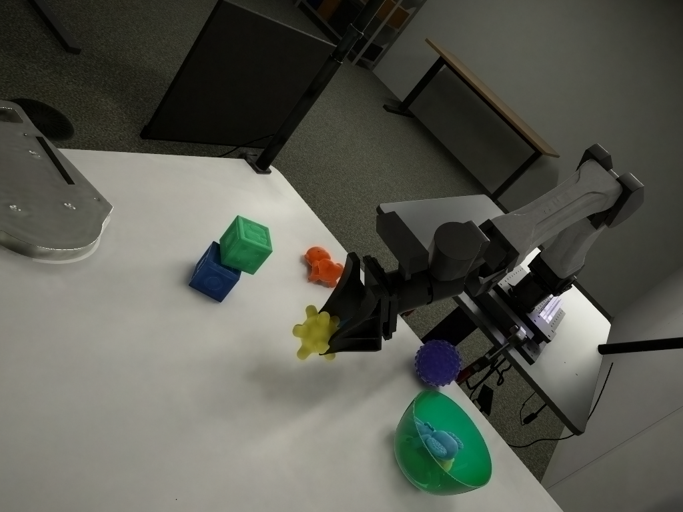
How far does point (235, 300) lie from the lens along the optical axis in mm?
811

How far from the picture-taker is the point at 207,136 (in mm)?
2412

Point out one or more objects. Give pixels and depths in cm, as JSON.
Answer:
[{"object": "green cube", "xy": [251, 243], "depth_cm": 74.4}, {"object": "purple ball", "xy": [428, 359], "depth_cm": 94.5}, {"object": "blue cube", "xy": [213, 281], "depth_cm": 76.6}, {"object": "green bowl", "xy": [427, 478], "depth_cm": 72.5}]

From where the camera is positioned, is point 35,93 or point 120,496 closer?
point 120,496

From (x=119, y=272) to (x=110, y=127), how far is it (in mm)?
1584

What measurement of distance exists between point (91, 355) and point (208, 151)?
1953 mm

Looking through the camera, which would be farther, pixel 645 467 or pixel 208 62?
pixel 208 62

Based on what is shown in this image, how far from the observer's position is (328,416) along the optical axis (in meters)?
0.76

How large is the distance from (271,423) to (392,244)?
277 mm

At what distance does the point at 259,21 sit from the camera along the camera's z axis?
6.770 feet

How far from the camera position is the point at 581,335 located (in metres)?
1.45

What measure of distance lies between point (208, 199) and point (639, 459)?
1.65 m

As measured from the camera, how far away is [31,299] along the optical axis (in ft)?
1.95

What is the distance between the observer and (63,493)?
47.9cm

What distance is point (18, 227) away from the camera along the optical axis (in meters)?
0.62

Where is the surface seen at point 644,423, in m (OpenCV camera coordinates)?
(1.144, 0.633, 2.023)

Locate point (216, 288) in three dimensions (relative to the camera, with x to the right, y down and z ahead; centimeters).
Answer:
(-18.0, 4.6, 77.0)

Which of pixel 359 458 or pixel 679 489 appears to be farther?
pixel 679 489
